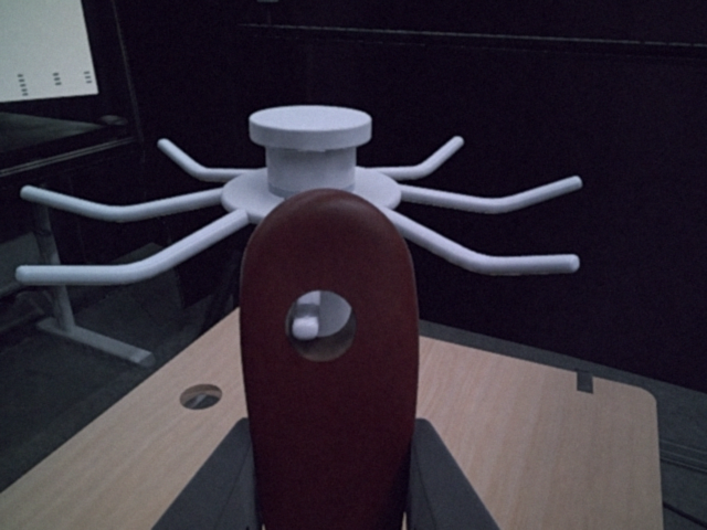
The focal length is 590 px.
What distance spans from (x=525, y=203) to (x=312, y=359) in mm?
76

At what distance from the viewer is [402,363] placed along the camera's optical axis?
0.256 ft

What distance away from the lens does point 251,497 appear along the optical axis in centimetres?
8.0

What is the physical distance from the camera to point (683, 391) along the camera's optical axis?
5.782 feet

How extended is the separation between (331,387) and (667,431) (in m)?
1.802

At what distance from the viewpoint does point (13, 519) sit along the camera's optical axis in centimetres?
54.6

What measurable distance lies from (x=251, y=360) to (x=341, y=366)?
1.2cm

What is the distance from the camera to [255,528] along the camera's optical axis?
0.274ft

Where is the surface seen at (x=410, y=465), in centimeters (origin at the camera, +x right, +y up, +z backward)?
(0.8, -2.8, -8.3)

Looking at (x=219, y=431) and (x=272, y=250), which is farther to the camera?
(x=219, y=431)

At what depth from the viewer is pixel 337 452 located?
80mm

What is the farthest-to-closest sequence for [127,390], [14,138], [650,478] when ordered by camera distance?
[127,390] → [14,138] → [650,478]

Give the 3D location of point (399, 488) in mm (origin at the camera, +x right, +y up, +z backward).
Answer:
(6, -32, -83)

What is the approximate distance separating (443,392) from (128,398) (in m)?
0.386

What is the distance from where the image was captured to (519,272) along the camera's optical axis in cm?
9.9

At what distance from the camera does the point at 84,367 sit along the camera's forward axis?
182.5cm

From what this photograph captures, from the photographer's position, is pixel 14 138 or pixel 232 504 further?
pixel 14 138
